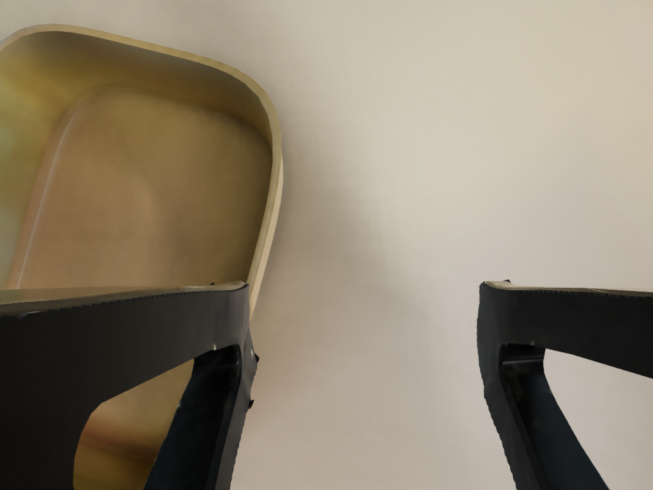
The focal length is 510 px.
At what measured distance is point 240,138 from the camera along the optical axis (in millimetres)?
219

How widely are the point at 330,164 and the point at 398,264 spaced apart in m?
0.052

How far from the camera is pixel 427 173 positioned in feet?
0.705

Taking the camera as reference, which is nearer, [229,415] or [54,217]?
[229,415]

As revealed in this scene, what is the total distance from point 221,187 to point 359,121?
6.6 cm

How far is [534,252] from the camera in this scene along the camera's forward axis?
211 mm

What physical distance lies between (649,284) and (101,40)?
9.08 inches

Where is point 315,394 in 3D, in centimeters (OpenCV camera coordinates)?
(-0.4, 6.4, 21.6)

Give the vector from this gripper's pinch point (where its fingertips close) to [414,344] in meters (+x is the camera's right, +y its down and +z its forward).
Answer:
(0.030, 0.029, 0.122)

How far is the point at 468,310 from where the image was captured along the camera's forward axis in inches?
8.35

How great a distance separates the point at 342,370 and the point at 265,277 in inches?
2.02

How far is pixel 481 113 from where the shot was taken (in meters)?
0.214

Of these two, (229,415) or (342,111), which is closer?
(229,415)

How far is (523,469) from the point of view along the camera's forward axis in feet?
0.229

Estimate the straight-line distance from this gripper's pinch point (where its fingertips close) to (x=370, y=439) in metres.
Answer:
0.141

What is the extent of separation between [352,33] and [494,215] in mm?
99

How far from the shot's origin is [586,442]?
0.680 feet

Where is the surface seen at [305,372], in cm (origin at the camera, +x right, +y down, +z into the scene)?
(-0.9, 5.4, 21.7)

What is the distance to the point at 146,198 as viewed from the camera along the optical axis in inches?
8.73

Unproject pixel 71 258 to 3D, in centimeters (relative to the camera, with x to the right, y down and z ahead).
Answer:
(-11.2, 0.6, 22.4)

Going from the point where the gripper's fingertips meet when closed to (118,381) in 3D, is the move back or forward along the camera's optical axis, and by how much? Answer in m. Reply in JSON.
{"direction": "back", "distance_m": 0.054}

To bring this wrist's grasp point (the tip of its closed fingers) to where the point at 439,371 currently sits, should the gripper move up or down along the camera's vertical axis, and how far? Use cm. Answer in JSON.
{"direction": "down", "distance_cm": 4.0}

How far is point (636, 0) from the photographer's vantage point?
210mm

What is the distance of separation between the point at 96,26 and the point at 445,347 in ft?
0.684

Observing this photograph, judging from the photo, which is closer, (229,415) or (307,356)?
(229,415)
